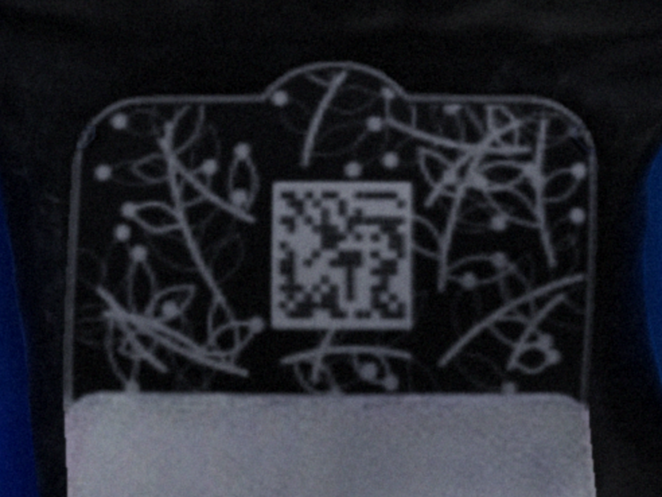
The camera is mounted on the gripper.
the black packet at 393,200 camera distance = 11 cm
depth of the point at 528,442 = 11 cm
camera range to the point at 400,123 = 11 cm
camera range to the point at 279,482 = 11 cm
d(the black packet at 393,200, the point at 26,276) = 4 cm
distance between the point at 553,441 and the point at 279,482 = 3 cm
